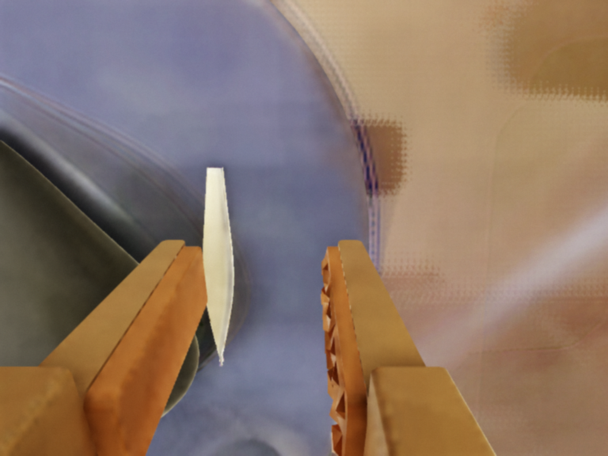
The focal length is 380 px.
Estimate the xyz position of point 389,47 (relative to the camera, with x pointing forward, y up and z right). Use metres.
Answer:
(0.103, 0.050, 0.023)

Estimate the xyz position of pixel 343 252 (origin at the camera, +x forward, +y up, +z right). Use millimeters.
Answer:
(65, -4, 7)

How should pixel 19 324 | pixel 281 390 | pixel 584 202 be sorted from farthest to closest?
pixel 281 390 → pixel 584 202 → pixel 19 324

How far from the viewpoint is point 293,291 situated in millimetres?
125

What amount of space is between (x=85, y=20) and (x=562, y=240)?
154 mm

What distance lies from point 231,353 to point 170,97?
3.39 inches

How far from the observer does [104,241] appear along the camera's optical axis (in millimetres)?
107

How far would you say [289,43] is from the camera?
0.329 feet

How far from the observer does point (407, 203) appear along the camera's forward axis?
11.8 centimetres

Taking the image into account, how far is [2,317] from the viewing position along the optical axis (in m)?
0.093

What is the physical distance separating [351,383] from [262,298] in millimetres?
89

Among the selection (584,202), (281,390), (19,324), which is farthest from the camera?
(281,390)

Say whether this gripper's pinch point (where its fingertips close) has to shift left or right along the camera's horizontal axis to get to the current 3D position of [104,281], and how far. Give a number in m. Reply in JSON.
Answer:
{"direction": "left", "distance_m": 0.045}

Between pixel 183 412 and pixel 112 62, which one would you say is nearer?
pixel 112 62

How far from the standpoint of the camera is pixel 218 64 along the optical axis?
10.2cm

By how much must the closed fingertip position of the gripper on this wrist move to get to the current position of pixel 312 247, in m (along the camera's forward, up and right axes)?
(0.049, 0.002, 0.010)

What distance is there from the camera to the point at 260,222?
4.60 inches

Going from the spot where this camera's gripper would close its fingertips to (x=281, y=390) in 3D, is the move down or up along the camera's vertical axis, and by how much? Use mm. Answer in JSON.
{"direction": "down", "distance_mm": 51}

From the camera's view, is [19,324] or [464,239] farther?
[464,239]

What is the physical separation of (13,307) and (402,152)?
11.1 centimetres

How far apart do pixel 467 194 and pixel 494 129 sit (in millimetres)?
20

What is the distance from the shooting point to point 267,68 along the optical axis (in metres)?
0.102

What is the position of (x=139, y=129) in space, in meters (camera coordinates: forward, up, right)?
(0.108, 0.028, -0.047)

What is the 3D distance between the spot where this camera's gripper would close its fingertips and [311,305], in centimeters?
5.9

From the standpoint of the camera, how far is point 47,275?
94 mm

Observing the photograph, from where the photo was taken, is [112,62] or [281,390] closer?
[112,62]

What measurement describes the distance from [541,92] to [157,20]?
0.352ft
